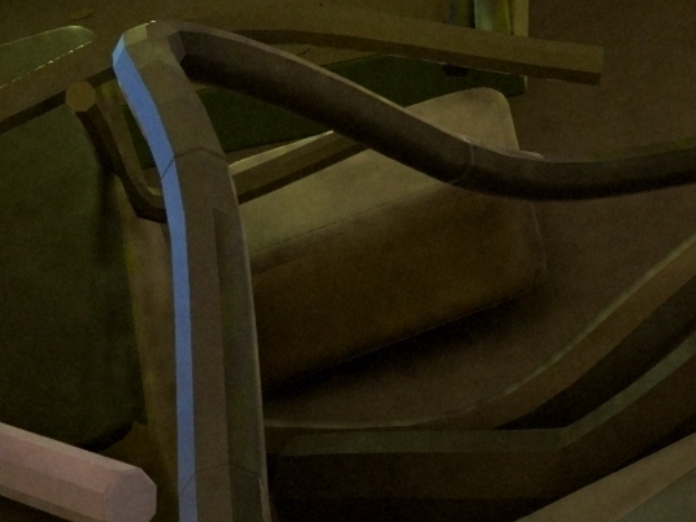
Prompt: Calculate the distance from the surface at x=455, y=518 to the surface at x=675, y=5. (in millimetres)
Response: About 193 mm apart.

Prompt: Pick the farther one: the surface at x=20, y=249 or the surface at x=240, y=111.
Response: The surface at x=240, y=111 lies farther out.

Prompt: Give the depth of the surface at x=59, y=109 relative to the camera. (in millimetres)
Response: That's 298 mm.

Prompt: In this picture, how far from the camera is the surface at x=675, y=5, in millimetres?
Response: Estimated at 432 mm.

